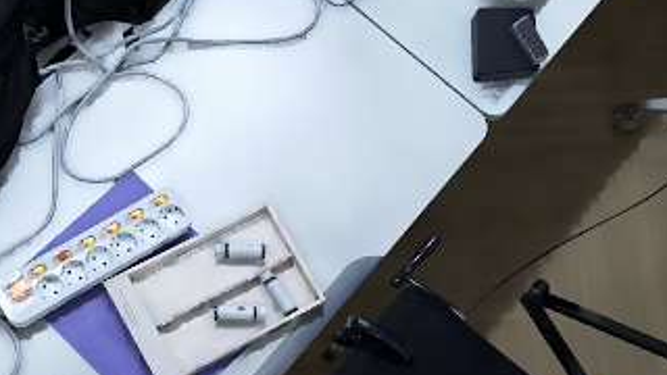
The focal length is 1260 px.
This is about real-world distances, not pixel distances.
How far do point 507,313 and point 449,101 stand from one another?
0.810 metres

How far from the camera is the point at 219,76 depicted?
207.2cm

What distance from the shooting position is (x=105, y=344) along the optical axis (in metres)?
1.901

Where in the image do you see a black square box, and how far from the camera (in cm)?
(488, 55), 212.4 cm

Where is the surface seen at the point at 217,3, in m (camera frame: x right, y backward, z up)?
(-0.193, -2.113, 0.308)

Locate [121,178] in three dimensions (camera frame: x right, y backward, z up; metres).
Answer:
(-0.332, -1.989, 0.014)

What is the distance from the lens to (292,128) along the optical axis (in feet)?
6.775

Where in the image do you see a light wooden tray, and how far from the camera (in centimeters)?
(186, 334), 192.4 centimeters

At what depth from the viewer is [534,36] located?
2128 millimetres

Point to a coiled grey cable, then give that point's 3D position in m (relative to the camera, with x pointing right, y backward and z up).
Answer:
[186,111], at (-0.236, -2.034, 0.122)

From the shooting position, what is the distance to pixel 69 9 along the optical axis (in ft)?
6.519

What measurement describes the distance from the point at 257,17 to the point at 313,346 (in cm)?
85.4

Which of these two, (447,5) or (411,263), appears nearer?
(411,263)

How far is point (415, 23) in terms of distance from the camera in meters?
2.165

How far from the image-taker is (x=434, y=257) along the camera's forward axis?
2.803 meters

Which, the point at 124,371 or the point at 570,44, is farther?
the point at 570,44

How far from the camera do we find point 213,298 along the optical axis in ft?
6.396

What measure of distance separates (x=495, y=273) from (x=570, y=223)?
0.738 feet

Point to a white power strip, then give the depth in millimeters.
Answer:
[155, 217], 1935 millimeters

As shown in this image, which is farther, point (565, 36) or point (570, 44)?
point (570, 44)

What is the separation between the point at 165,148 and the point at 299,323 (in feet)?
1.155
